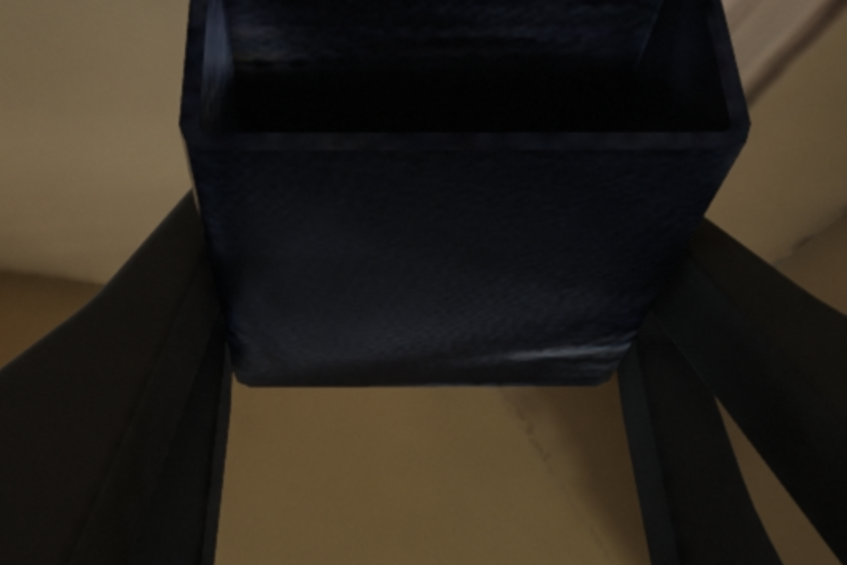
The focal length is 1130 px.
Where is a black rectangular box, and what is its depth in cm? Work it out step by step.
Pixel: (565, 139)
Endpoints: (185, 152), (741, 150)
Apparent size = √((741 - 185)² + (152 - 150)²) = 556 px
Physical size ≈ 4.1 cm
Depth = focal length × physical size / apparent size = 1130 × 4.1 / 556 = 8.3 cm
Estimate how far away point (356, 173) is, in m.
0.086
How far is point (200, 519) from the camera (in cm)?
10.5
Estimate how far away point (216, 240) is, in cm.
9.5
